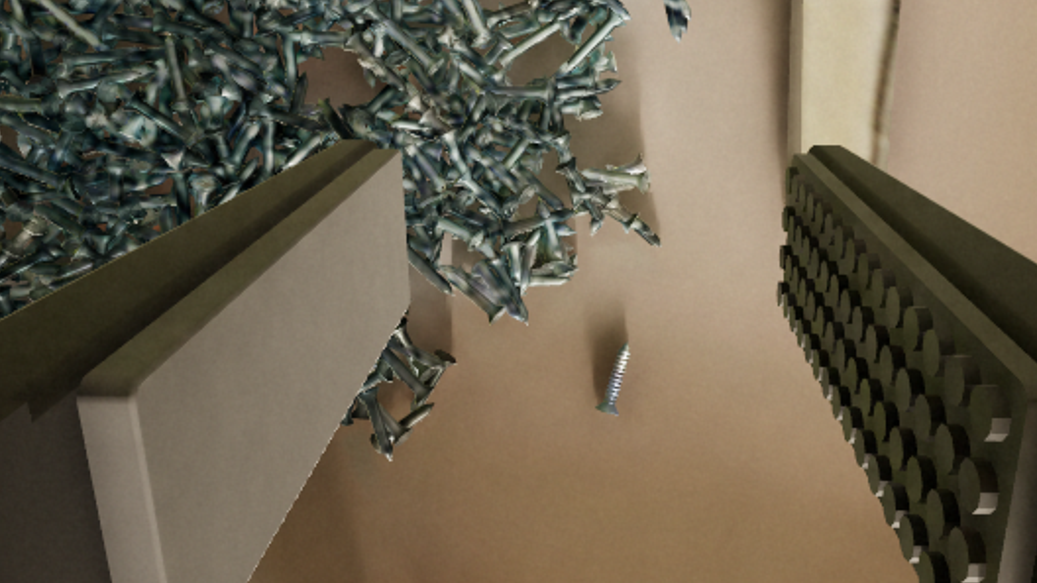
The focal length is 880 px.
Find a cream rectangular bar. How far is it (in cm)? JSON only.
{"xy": [849, 32], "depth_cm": 22.7}
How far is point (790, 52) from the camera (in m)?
0.244
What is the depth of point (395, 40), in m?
0.233
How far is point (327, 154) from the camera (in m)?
0.097
